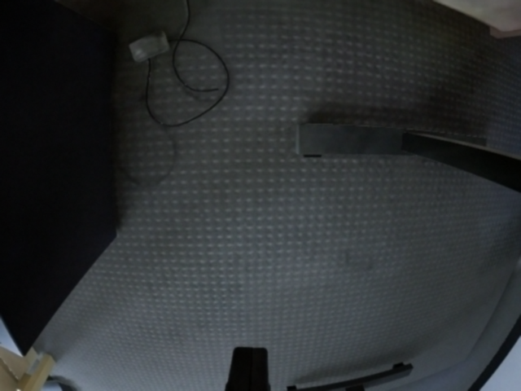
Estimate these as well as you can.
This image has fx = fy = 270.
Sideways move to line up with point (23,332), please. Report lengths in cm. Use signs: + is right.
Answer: -36.0
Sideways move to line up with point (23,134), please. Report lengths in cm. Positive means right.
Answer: -34.1
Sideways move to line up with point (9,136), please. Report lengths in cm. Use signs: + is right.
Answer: -33.8
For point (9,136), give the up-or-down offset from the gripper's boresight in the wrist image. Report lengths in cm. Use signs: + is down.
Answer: -15.3
